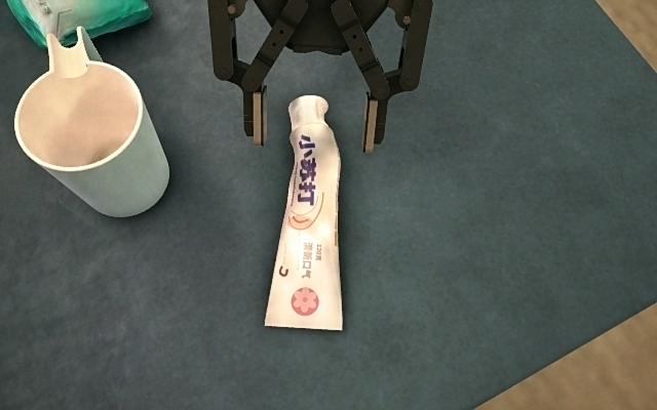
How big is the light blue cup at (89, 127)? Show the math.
Real size ~ 11.6 cm
Edges: (41, 76), (157, 200)
Apparent size = sqrt((157 - 41)**2 + (200 - 76)**2) = 170 px
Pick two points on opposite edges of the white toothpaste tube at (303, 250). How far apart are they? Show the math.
Real size ~ 15.1 cm
Edges: (303, 125), (303, 327)
Apparent size = 327 - 125 = 202 px
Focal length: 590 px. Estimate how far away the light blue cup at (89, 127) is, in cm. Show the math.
Depth = focal length * real size / apparent size = 590 * 11.6 / 170 = 40.3 cm
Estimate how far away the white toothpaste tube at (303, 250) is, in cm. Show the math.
Depth = focal length * real size / apparent size = 590 * 15.1 / 202 = 44.1 cm
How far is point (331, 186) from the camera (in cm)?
43.7
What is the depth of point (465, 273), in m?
0.443
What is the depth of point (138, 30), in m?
0.518
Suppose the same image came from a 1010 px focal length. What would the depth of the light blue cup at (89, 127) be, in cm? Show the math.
Depth = focal length * real size / apparent size = 1010 * 11.6 / 170 = 68.9 cm
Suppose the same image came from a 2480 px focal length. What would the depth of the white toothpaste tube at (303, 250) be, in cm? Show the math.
Depth = focal length * real size / apparent size = 2480 * 15.1 / 202 = 185.4 cm
